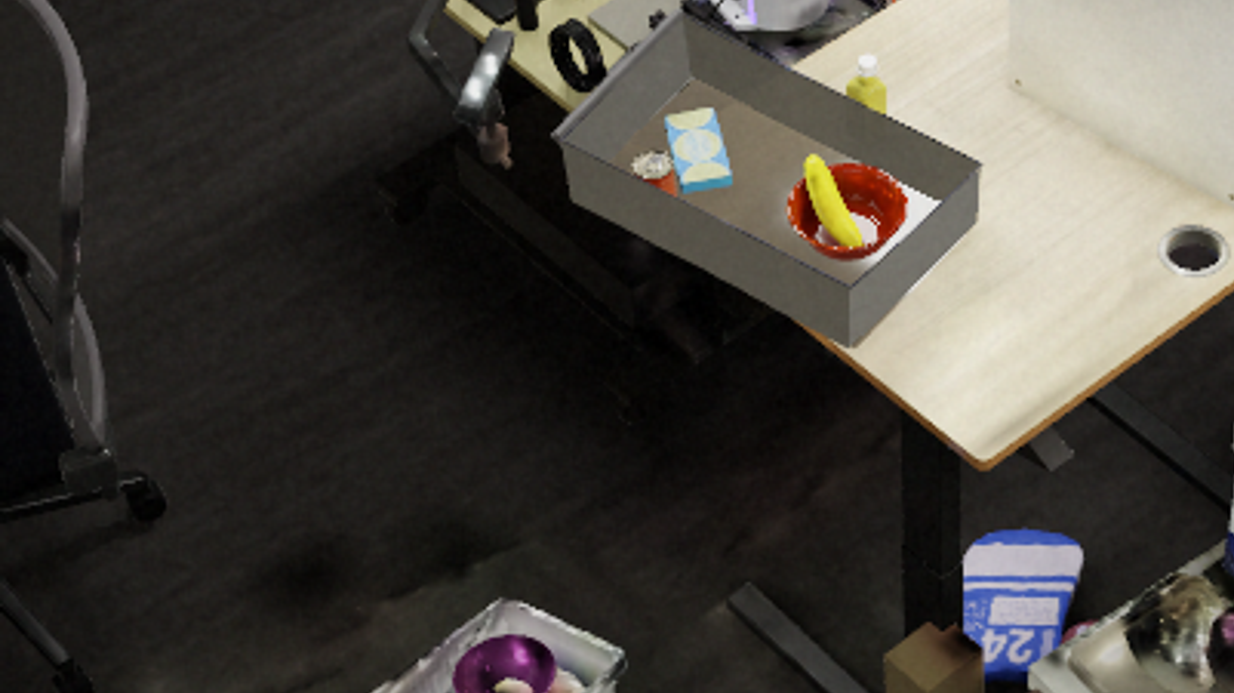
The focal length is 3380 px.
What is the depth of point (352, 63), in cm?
623.6
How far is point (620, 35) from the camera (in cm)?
506.0
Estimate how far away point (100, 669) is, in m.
5.297
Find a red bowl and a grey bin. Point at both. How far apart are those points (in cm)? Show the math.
Red bowl: pixel (881, 217), depth ≈ 446.3 cm
Grey bin: pixel (724, 235), depth ≈ 433.9 cm
Difference in the image plane ≈ 20.6 cm
Depth difference = 446.3 - 433.9 = 12.4 cm
Total distance = √(difference in the image plane² + depth difference²) = √(20.6² + 12.4²) = 24.0 cm
